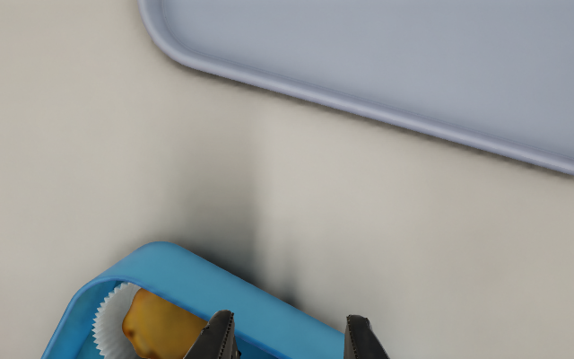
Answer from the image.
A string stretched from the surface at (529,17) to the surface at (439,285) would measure 15 centimeters.
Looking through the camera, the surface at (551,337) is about 21 centimeters away.
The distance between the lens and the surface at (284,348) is 16 centimeters.
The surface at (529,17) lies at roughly 19 centimeters from the camera.
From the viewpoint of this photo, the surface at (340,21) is 19 centimeters away.
